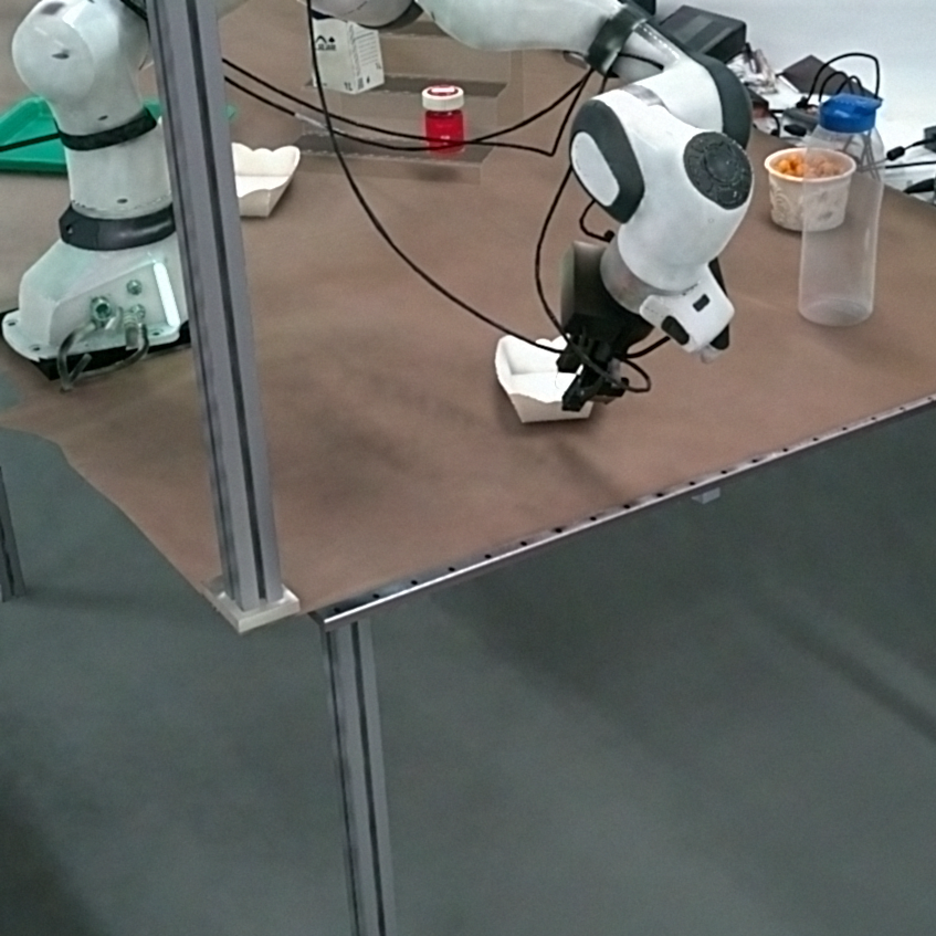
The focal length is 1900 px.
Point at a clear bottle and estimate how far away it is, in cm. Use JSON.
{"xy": [839, 209], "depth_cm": 211.2}
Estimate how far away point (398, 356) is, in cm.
214.8
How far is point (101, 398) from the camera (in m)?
2.07
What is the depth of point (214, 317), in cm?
153.8
